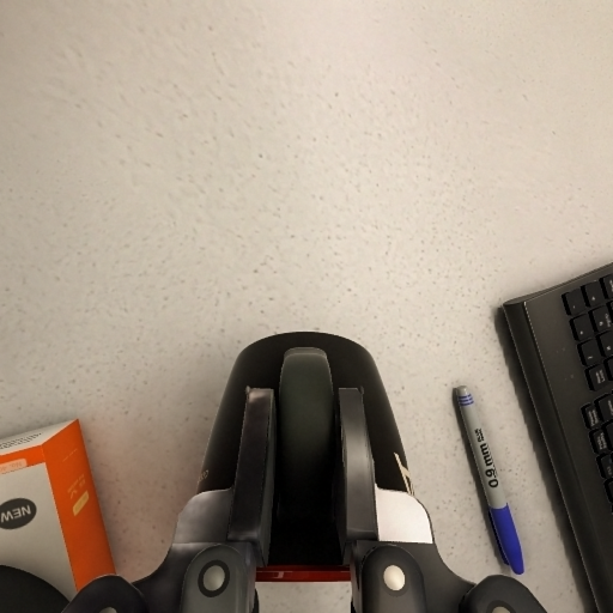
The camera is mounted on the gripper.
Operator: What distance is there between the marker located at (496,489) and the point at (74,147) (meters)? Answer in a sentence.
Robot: The vector from the marker located at (496,489) to the point at (74,147) has a length of 0.350 metres.
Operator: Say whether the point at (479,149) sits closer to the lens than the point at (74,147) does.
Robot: No.
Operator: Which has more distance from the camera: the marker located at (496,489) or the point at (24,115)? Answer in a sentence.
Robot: From the camera's viewpoint, the farther of the point at (24,115) and the marker located at (496,489) is the marker located at (496,489).
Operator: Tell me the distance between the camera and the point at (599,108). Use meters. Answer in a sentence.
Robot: The point at (599,108) sits 0.292 metres from the camera.
